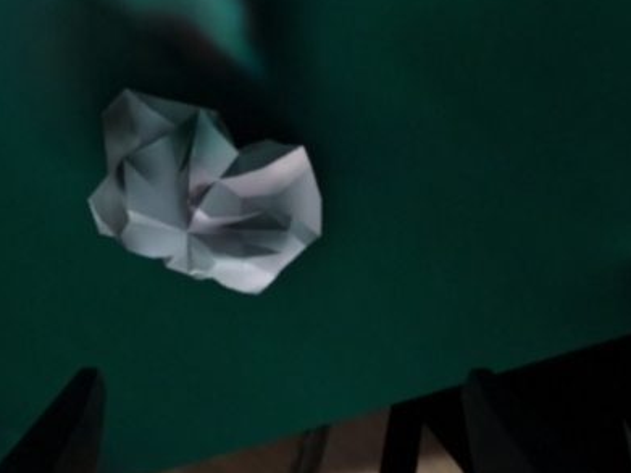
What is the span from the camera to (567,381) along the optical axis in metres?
0.981

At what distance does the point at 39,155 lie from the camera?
25.4cm

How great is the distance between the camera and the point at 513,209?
0.733 ft

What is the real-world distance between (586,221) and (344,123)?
0.090 meters

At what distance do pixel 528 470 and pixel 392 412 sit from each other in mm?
926

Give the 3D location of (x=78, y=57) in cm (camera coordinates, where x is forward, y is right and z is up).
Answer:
(22.8, -9.0, 6.6)

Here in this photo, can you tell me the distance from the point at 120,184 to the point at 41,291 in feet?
0.435

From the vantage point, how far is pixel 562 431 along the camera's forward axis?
1029mm

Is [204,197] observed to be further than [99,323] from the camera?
No

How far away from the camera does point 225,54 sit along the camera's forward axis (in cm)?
21.6

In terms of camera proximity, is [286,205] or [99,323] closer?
[286,205]

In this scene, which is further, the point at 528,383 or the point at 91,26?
the point at 528,383

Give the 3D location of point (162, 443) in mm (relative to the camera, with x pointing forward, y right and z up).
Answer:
(342, -93, -126)

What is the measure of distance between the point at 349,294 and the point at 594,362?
82.6 cm

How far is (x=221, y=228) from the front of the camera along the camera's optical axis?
0.204 metres

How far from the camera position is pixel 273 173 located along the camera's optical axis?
20.1 cm

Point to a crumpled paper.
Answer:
[268, 217]

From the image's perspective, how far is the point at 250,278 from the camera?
21.6 centimetres
